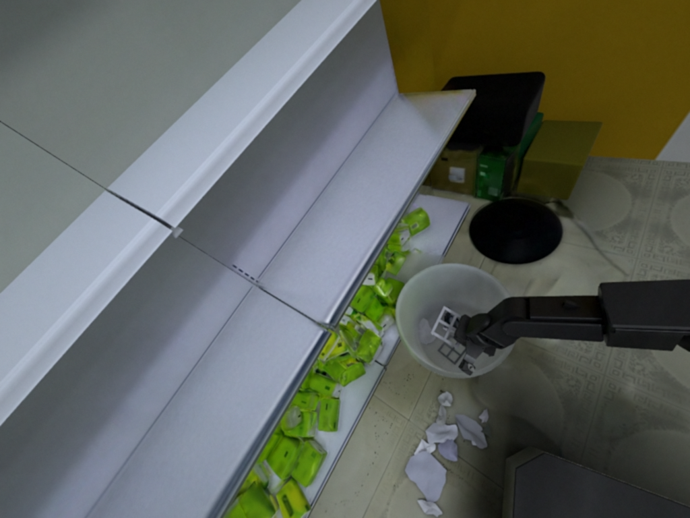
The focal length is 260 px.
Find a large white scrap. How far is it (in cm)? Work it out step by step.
Position in the image: (432, 485)
Edges: (416, 484), (441, 465)
Span in pixels = √((441 - 416)² + (484 - 465)²) = 31 px
Real span ≈ 11.3 cm
Distance = focal length × real span / span in pixels = 260 × 11.3 / 31 = 94.8 cm
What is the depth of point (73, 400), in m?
0.510
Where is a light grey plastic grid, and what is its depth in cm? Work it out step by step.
Position in the image: (450, 327)
Edges: (443, 341), (457, 313)
Span in pixels = √((457 - 443)² + (341 - 313)²) = 31 px
Real span ≈ 9.2 cm
Distance = focal length × real span / span in pixels = 260 × 9.2 / 31 = 77.2 cm
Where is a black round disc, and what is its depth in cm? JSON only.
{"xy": [512, 231], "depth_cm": 119.1}
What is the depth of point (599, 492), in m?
0.622
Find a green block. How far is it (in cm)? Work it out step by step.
Position in the image: (367, 342)
Edges: (361, 358), (375, 332)
Span in pixels = √((375 - 361)² + (358 - 332)²) = 30 px
Real span ≈ 11.3 cm
Distance = focal length × real span / span in pixels = 260 × 11.3 / 30 = 97.9 cm
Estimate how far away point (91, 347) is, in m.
0.507
